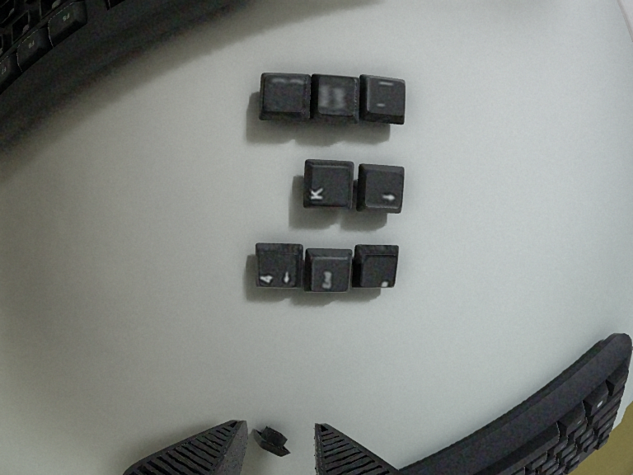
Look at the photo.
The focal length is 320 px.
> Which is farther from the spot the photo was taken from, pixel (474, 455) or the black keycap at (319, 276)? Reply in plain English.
The more distant is pixel (474, 455).
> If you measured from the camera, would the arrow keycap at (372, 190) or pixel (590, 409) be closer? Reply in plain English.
It's the arrow keycap at (372, 190).
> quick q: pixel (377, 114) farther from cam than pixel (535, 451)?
No.
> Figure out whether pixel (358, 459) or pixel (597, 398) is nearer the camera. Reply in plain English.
Pixel (358, 459), I think.
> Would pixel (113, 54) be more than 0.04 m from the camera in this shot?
Yes.
